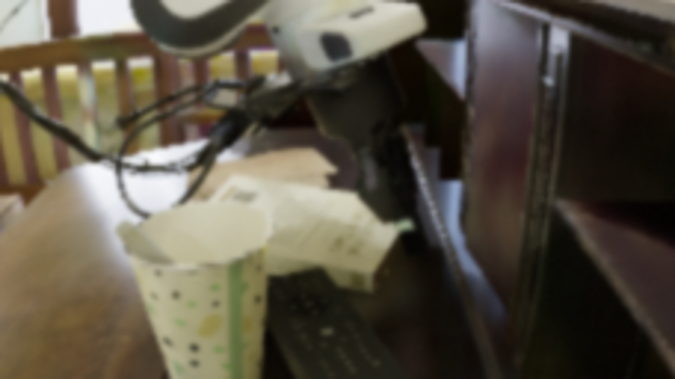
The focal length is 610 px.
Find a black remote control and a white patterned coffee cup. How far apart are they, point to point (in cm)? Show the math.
Black remote control: pixel (318, 318), depth ≈ 41.9 cm
White patterned coffee cup: pixel (214, 238), depth ≈ 39.5 cm
Difference in the image plane ≈ 8.6 cm
Depth difference = 41.9 − 39.5 = 2.4 cm
Straight-line distance = √(difference in the image plane² + depth difference²) = √(8.6² + 2.4²) = 8.9 cm
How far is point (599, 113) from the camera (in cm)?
29.8
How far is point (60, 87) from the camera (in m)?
1.412
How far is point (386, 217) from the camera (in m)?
0.501
